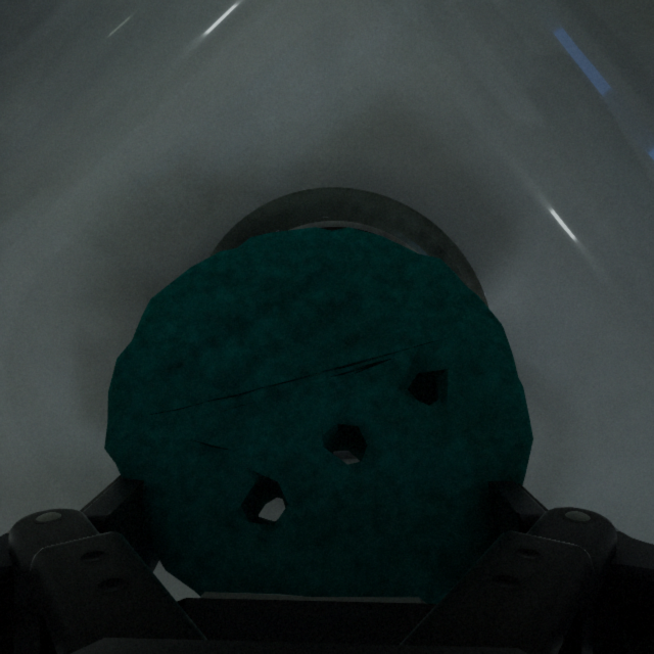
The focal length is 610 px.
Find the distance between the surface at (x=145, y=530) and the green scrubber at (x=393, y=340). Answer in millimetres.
Roughly 68 mm
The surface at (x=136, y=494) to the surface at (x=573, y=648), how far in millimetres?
Roughly 86 mm
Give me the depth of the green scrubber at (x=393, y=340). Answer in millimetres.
Roughly 141 mm
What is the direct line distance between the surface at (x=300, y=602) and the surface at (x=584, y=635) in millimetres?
Roughly 36 mm
